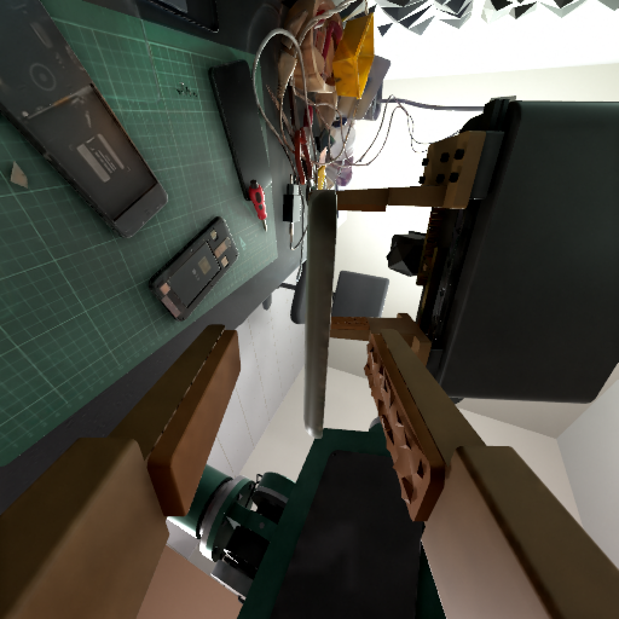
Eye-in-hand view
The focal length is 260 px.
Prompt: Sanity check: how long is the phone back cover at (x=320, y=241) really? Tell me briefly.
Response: Roughly 6.8 centimetres at its longest.

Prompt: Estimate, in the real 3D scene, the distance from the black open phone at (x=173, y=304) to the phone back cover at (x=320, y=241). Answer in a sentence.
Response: They're about 30.8 centimetres apart.

